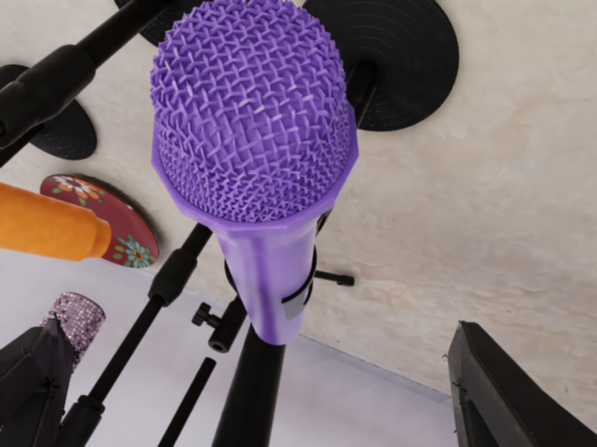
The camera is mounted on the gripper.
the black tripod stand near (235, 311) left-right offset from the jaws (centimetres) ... 4.1 left
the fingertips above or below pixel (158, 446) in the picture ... above
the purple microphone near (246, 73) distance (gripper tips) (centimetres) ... 6.6
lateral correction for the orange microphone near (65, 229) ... left
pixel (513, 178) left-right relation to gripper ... right
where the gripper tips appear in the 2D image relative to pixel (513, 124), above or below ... below
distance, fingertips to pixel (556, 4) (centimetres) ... 26.8
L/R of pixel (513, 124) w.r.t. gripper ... right
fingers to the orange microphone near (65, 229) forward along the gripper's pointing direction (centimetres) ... 11.9
